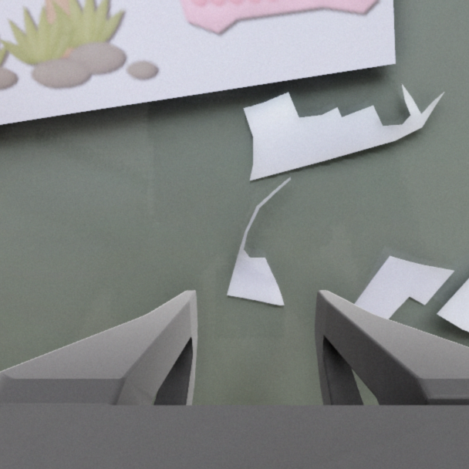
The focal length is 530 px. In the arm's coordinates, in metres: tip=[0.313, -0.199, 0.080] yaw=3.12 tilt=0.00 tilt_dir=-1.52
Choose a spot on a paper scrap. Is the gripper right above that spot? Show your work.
Paper scrap: pixel (249, 274)
Where the gripper would land: (254, 275)
Offset right in the picture ≈ -0.002 m
Offset up in the picture ≈ 0.000 m
Picture right, in the arm's axes = (cos(yaw), sin(yaw)) = (cos(3.12), sin(3.12)) = (-1.000, 0.022)
Picture up, in the arm's axes = (-sin(yaw), cos(yaw)) = (-0.022, -1.000)
Move = offset right * picture right + offset up * picture up = -0.002 * (-1.000, 0.022) + 0.000 * (-0.022, -1.000) = (0.002, 0.000) m
Target = tip + move = (0.313, -0.199) + (0.002, 0.000) = (0.315, -0.199) m
Length of the move = sqrt(0.002^2 + 0.000^2) = 0.002 m
Lined up (within 0.02 m)? 0.002 < 0.02, so yes
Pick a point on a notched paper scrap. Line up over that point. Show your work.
Notched paper scrap: pixel (285, 149)
Where the gripper would land: (254, 275)
Offset right in the picture ≈ 0.008 m
Offset up in the picture ≈ 0.041 m
Picture right, in the arm's axes = (cos(yaw), sin(yaw)) = (cos(3.12), sin(3.12)) = (-1.000, 0.022)
Picture up, in the arm's axes = (-sin(yaw), cos(yaw)) = (-0.022, -1.000)
Move = offset right * picture right + offset up * picture up = 0.008 * (-1.000, 0.022) + 0.041 * (-0.022, -1.000) = (-0.009, -0.041) m
Target = tip + move = (0.313, -0.199) + (-0.009, -0.041) = (0.304, -0.240) m
Length of the move = sqrt((-0.009)^2 + (-0.041)^2) = 0.042 m
Lined up to begin with (within 0.02 m)? 0.042 >= 0.02, so no
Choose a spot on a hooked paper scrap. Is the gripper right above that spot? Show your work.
Hooked paper scrap: pixel (416, 279)
Where the gripper would land: (254, 275)
Offset right in the picture ≈ 0.051 m
Offset up in the picture ≈ -0.001 m
Picture right, in the arm's axes = (cos(yaw), sin(yaw)) = (cos(3.12), sin(3.12)) = (-1.000, 0.022)
Picture up, in the arm's axes = (-sin(yaw), cos(yaw)) = (-0.022, -1.000)
Move = offset right * picture right + offset up * picture up = 0.051 * (-1.000, 0.022) + (-0.001) * (-0.022, -1.000) = (-0.051, 0.002) m
Target = tip + move = (0.313, -0.199) + (-0.051, 0.002) = (0.262, -0.197) m
Length of the move = sqrt((-0.051)^2 + 0.002^2) = 0.051 m
Lined up (within 0.02 m)? 0.051 >= 0.02, so no
